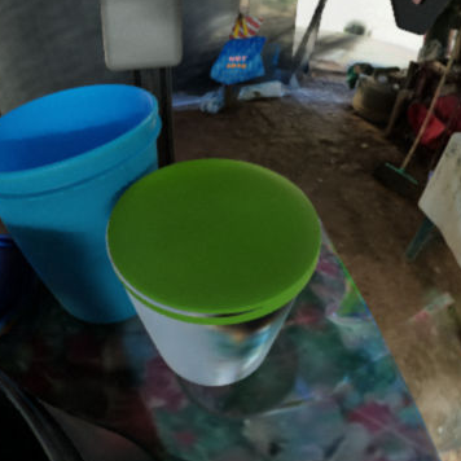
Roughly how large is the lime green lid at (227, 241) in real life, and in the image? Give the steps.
Actual size ≈ 12.5 cm
Edge pixels: (107, 241), (321, 241)
Apparent size = 321 - 107 = 214 px
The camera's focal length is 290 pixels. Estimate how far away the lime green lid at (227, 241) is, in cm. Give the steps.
Depth = focal length × actual size / apparent size = 290 × 12.5 / 214 = 16.9 cm
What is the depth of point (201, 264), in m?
0.149
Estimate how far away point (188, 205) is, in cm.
18.6
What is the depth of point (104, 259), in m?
0.230
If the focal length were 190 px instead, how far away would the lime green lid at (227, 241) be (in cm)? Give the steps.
Depth = focal length × actual size / apparent size = 190 × 12.5 / 214 = 11.1 cm
